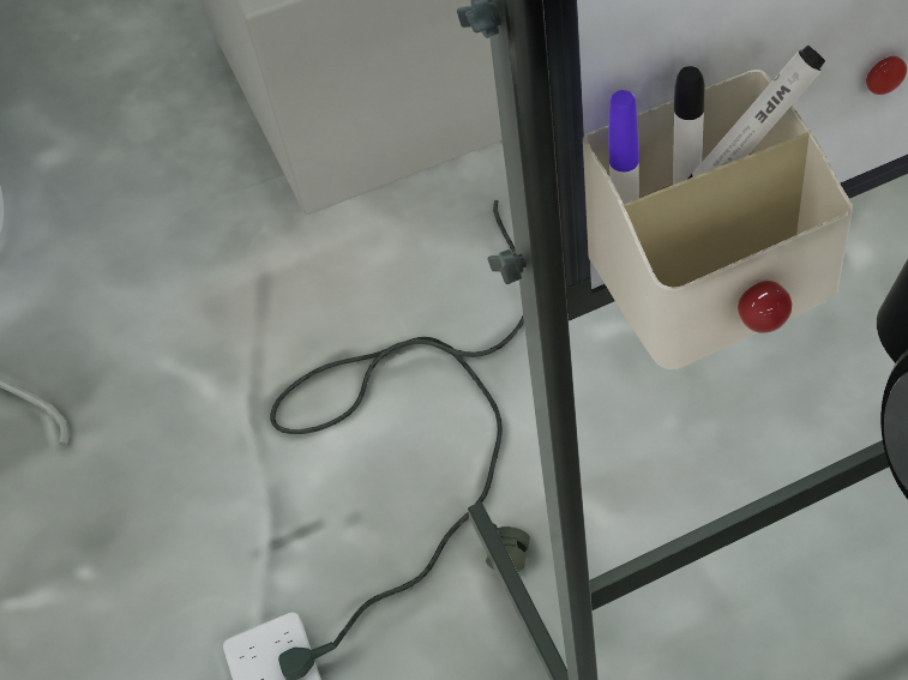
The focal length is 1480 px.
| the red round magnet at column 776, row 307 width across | 3.0 cm. |
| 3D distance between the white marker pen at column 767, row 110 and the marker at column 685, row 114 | 4.6 cm. |
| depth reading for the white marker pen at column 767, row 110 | 82.3 cm. |
